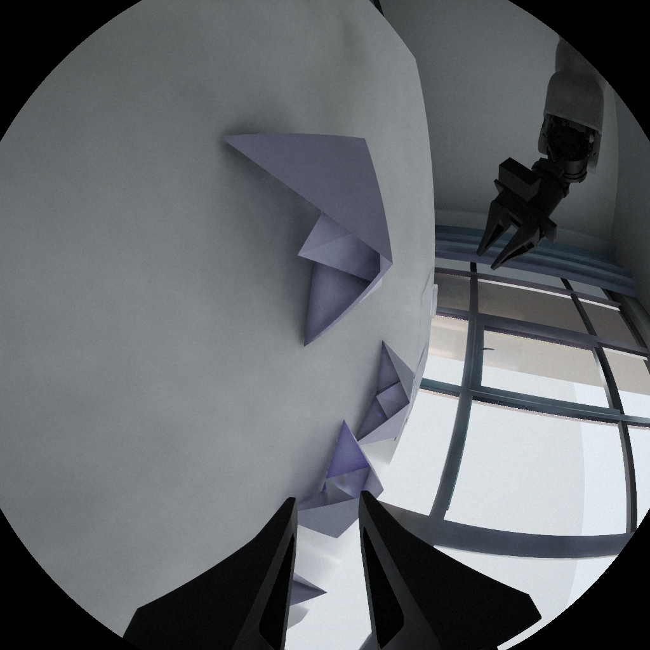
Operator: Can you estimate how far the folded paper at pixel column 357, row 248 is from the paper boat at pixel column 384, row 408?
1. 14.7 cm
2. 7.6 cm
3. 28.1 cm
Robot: 3
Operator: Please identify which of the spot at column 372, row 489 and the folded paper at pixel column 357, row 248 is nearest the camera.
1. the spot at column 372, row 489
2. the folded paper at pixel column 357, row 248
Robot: 2
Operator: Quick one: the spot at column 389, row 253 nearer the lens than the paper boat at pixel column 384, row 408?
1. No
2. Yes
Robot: 2
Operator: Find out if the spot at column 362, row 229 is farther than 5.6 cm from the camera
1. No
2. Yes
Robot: 2
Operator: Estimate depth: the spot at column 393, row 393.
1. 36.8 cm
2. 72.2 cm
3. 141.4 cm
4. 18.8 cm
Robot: 1
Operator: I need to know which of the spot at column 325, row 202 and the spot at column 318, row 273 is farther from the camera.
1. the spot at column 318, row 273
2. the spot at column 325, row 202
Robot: 1
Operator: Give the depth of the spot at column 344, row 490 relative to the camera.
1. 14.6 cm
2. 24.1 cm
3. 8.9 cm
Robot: 2
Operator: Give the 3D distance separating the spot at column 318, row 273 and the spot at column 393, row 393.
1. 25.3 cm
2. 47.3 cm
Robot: 1
